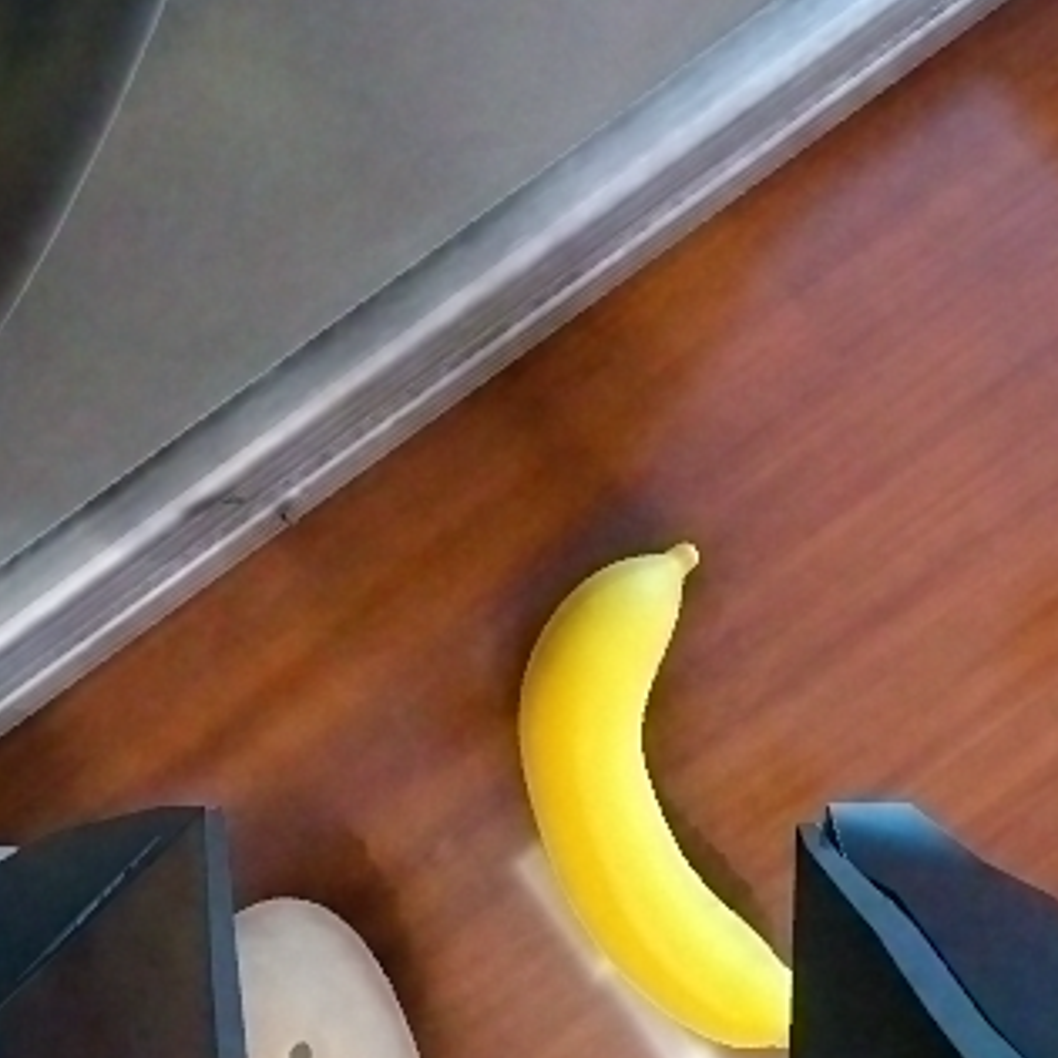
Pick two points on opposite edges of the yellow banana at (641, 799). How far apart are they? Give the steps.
Real size ~ 7.6 cm
Edges: (591, 575), (693, 1030)
Size in pixels = sqrt((693 - 591)**2 + (1030 - 575)**2) = 466 px
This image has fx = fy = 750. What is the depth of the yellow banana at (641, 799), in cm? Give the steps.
Depth = focal length * real size / size in pixels = 750 * 7.6 / 466 = 12.2 cm
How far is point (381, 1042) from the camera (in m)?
0.121
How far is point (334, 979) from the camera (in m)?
0.121
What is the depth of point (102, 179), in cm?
6.6
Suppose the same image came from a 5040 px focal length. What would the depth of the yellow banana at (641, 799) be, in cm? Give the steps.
Depth = focal length * real size / size in pixels = 5040 * 7.6 / 466 = 82.2 cm
